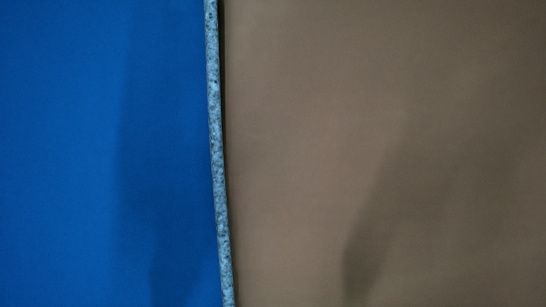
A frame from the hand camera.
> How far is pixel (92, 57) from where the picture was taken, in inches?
6.0
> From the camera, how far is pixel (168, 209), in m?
0.162
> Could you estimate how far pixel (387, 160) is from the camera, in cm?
16.8
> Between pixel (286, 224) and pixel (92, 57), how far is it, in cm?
8.2
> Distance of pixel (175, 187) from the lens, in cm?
16.1
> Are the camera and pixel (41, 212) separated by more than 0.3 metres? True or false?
False.
